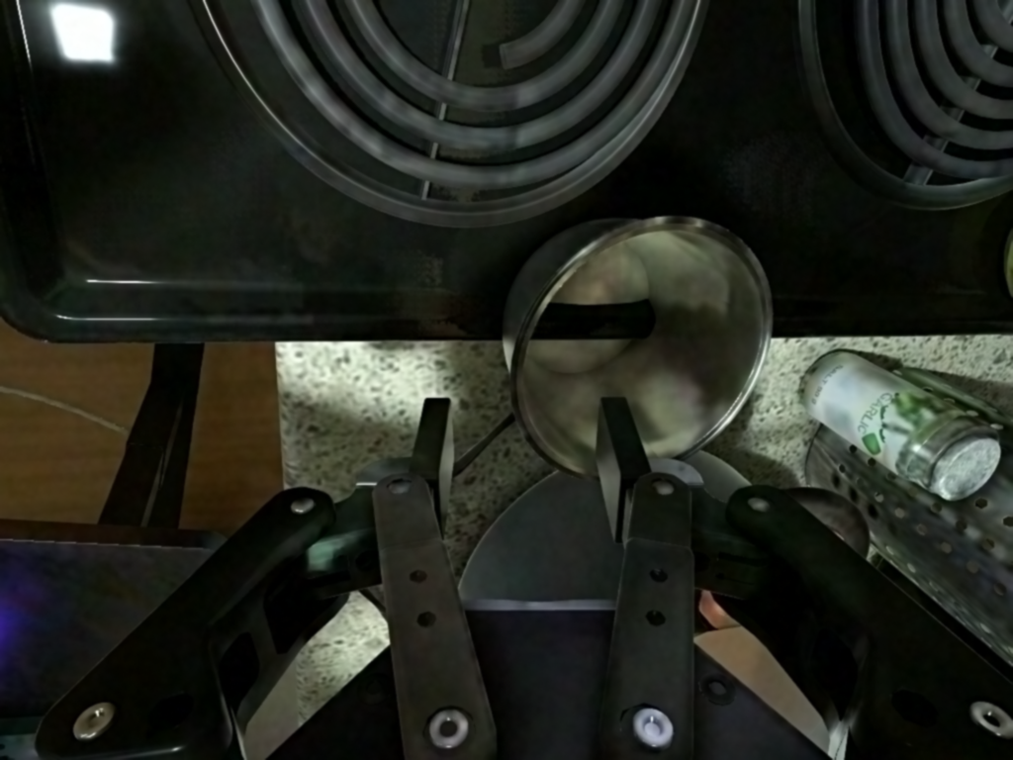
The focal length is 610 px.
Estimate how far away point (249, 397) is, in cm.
120.1
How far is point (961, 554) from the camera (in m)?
0.33
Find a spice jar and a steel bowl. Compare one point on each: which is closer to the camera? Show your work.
Spice jar: at (892, 427), depth: about 33.3 cm
Steel bowl: at (557, 403), depth: about 26.7 cm
Depths: 26.7 < 33.3
Answer: steel bowl
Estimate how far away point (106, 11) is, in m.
0.18
